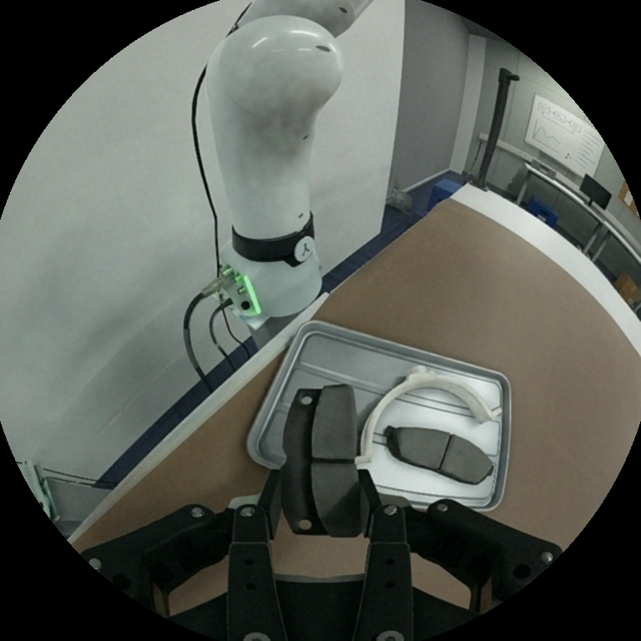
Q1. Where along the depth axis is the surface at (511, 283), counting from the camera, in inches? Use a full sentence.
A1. The surface at (511, 283) lies at roughly 11.4 in from the camera.

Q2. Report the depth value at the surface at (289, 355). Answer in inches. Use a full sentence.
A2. The surface at (289, 355) lies at roughly 8.2 in from the camera.

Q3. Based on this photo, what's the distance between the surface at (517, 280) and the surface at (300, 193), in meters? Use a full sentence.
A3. A straight line from the surface at (517, 280) to the surface at (300, 193) would be 0.377 m long.

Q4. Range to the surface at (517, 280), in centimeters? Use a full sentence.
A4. The surface at (517, 280) has a depth from the camera of 29.5 cm.

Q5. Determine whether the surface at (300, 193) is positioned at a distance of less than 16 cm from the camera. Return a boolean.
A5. False

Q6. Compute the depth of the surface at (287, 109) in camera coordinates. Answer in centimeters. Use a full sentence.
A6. Measured from the camera, the surface at (287, 109) is 11.5 cm away.

